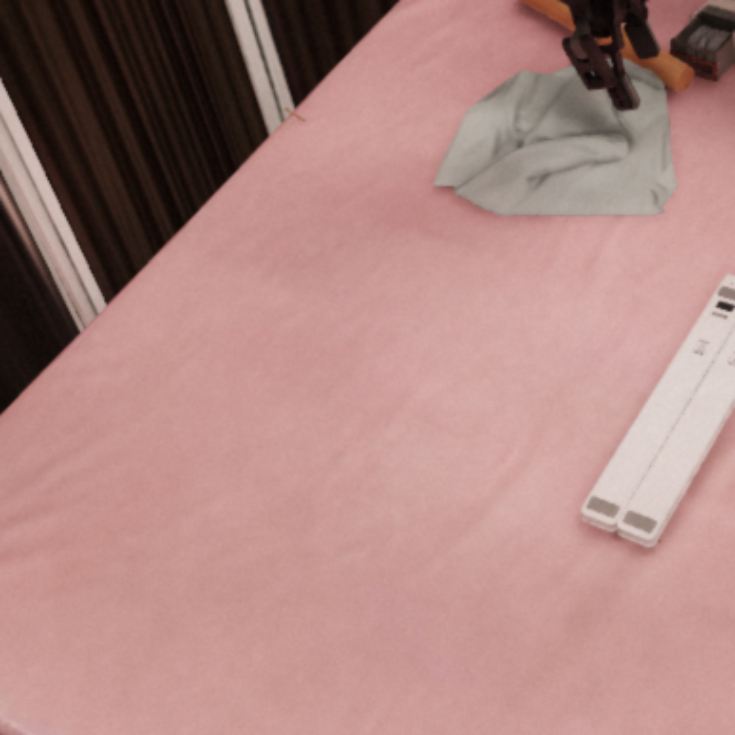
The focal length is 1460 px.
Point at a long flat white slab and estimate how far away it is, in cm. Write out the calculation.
Location: (734, 320)
Endpoints: (655, 388), (722, 427)
Span in the image = sqrt((722 - 655)^2 + (427 - 388)^2) = 78 px
Real span ≈ 6.4 cm
Distance from the camera = focal length * real span / span in the image = 1460 * 6.4 / 78 = 119.8 cm
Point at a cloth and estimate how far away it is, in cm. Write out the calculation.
Location: (544, 122)
Endpoints: (453, 137), (669, 137)
Span in the image = 669 - 453 = 216 px
Real span ≈ 20.8 cm
Distance from the camera = focal length * real span / span in the image = 1460 * 20.8 / 216 = 140.6 cm
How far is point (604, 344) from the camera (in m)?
1.23
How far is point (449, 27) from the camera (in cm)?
157.4
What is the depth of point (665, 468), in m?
1.11
